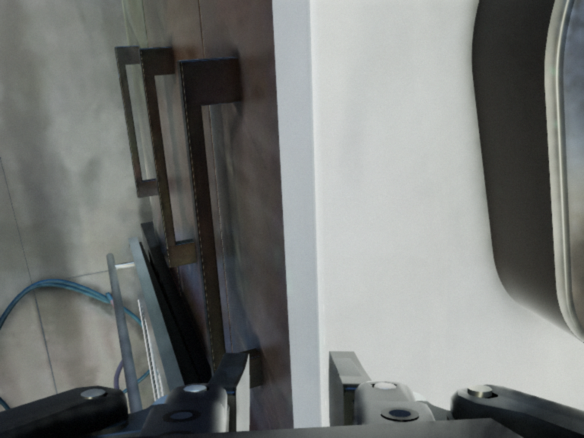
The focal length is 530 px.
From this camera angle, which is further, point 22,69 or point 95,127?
point 95,127

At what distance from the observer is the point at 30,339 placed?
1054 mm

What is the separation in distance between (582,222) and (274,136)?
0.14m

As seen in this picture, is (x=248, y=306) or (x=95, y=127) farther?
(x=95, y=127)

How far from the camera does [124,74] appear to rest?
2.384 feet

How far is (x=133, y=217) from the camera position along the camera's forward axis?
3.457 feet

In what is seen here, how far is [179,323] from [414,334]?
49.9cm

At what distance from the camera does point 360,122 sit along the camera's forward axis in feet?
0.65

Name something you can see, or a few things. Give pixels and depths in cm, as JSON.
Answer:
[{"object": "mini fridge door", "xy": [159, 333], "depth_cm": 65.8}, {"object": "drip tray", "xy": [522, 107], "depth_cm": 19.1}, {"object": "teal cable", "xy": [62, 285], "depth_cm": 103.5}]

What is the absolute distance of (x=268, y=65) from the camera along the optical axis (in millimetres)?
246

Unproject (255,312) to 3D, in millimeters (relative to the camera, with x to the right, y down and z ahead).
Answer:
(-24, 62, 350)

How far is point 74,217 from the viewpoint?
1012mm

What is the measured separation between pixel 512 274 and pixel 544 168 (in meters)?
0.06

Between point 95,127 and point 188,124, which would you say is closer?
point 188,124

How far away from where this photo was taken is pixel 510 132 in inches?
7.93

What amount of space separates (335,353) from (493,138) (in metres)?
0.12

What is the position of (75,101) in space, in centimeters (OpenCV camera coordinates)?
(-38.9, -21.1, 95.0)

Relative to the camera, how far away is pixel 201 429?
7.2cm
